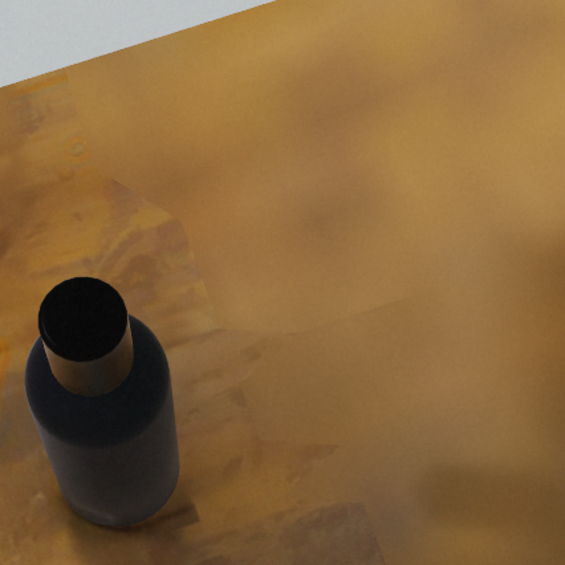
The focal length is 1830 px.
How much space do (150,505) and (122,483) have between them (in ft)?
0.13

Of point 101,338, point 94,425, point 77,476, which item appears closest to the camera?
point 101,338

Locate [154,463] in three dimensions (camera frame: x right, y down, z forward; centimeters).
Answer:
(-3.5, 5.0, 50.4)

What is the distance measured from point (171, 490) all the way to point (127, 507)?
0.02 metres

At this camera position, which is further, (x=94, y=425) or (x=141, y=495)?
(x=141, y=495)

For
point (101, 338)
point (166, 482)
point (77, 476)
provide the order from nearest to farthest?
1. point (101, 338)
2. point (77, 476)
3. point (166, 482)

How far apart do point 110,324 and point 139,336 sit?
3.9cm

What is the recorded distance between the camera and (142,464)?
495 millimetres

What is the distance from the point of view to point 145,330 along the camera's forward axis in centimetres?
46.7

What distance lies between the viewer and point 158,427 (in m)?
0.48

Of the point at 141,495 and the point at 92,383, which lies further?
the point at 141,495

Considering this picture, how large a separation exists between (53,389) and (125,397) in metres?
0.02

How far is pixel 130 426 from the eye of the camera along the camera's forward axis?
46.1 centimetres

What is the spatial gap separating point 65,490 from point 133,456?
5.8 cm

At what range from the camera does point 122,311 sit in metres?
0.42

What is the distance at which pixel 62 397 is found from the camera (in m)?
0.45

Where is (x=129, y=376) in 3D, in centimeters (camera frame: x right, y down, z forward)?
(-3.8, 2.3, 45.5)

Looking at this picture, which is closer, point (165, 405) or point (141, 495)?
point (165, 405)

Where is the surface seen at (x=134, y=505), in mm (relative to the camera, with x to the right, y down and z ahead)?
(-43, 65, 533)

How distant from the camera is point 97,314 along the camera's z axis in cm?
42.4

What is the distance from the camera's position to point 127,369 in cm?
44.8

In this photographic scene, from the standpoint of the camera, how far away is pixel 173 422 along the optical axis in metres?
0.50
